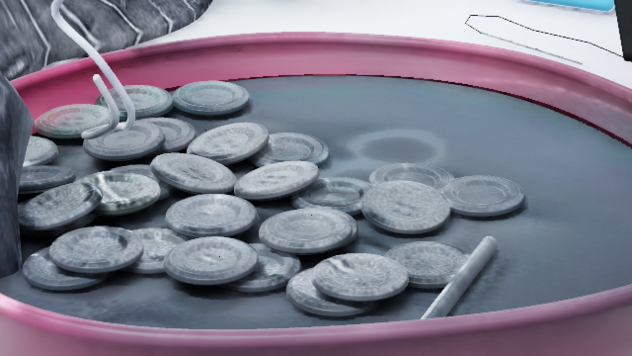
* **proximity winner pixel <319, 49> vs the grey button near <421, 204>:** the grey button near <421, 204>
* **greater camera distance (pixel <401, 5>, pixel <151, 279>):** pixel <401, 5>
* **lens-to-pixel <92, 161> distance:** 568 millimeters
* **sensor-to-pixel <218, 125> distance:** 594 millimeters
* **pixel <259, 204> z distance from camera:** 538 millimeters
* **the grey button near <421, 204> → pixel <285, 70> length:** 118 millimeters
